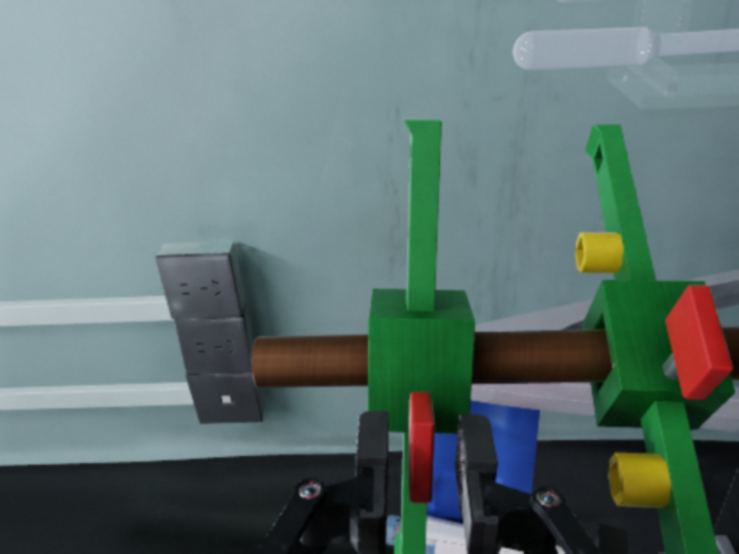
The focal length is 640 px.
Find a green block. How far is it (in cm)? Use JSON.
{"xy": [651, 377], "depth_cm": 17.6}
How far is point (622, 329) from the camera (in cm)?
18.4
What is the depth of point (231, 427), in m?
0.925
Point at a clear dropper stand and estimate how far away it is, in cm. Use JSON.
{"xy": [635, 81], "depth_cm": 25.5}
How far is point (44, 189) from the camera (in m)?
0.730
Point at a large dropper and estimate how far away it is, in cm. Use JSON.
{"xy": [530, 52], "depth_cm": 24.3}
